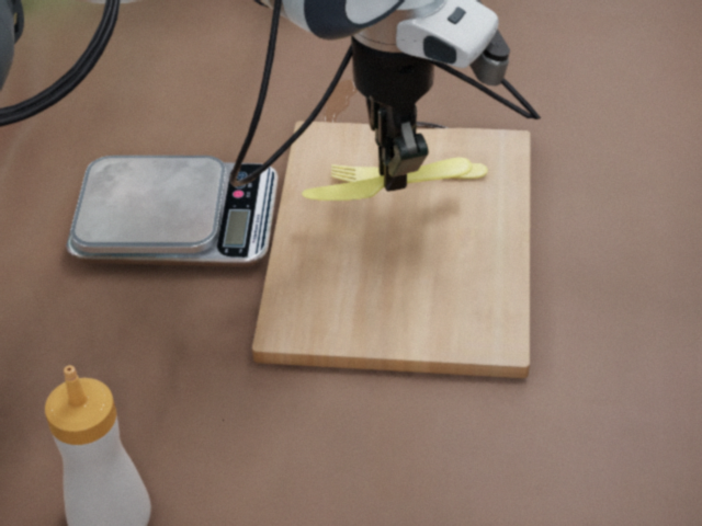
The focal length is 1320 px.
<question>What's the distance to the spot at pixel (350,415) from the camera position?
a) 9.62 m
b) 4.80 m
c) 2.39 m
d) 1.19 m</question>
<answer>d</answer>
<question>Find the depth of the white sauce bottle near (103,478).
a) 1.04 m
b) 2.06 m
c) 0.53 m</question>
<answer>a</answer>
<question>How far away from the viewer does the yellow knife near (350,187) sit?
a) 0.30 m
b) 0.62 m
c) 1.31 m</question>
<answer>c</answer>
<question>Is the silver kitchen scale near (147,217) nearer the camera than the spot at pixel (493,24), or is it the reverse?
a) the silver kitchen scale near (147,217)
b) the spot at pixel (493,24)</question>
<answer>b</answer>
<question>Estimate how far from the lens the spot at pixel (451,215) is.
a) 2.22 m
b) 1.34 m
c) 6.09 m
d) 3.68 m</question>
<answer>b</answer>
